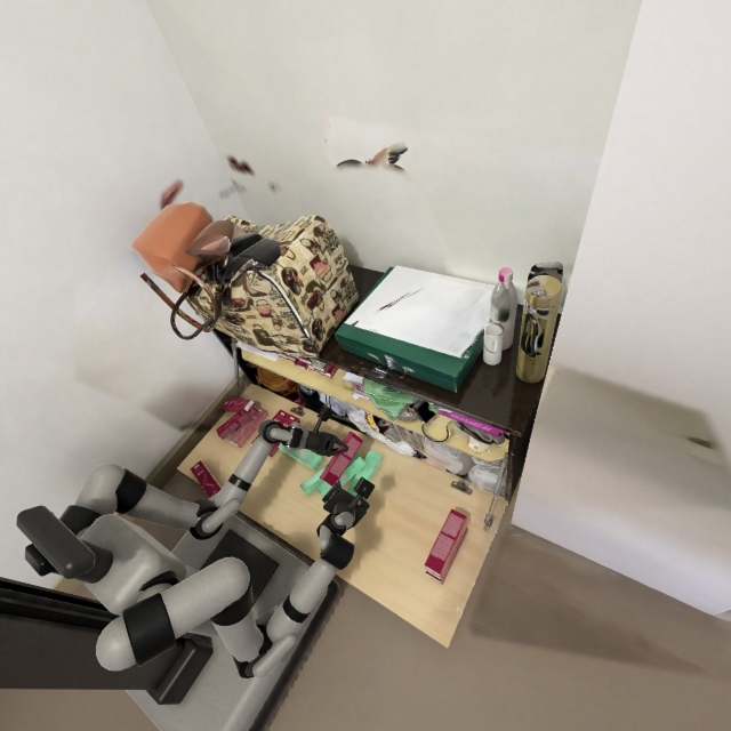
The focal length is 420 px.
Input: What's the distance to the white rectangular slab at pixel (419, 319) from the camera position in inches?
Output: Approximately 44.4 inches
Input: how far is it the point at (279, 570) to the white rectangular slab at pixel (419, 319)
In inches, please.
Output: Approximately 30.7 inches
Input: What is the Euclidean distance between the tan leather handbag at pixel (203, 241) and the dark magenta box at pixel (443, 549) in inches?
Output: Approximately 39.2 inches
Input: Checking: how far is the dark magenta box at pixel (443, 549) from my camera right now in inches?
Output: Approximately 44.4 inches
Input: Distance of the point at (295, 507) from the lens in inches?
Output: Approximately 55.5 inches
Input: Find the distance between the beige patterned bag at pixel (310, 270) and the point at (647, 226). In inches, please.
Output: Approximately 30.6 inches
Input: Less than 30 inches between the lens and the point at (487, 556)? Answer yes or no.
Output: No
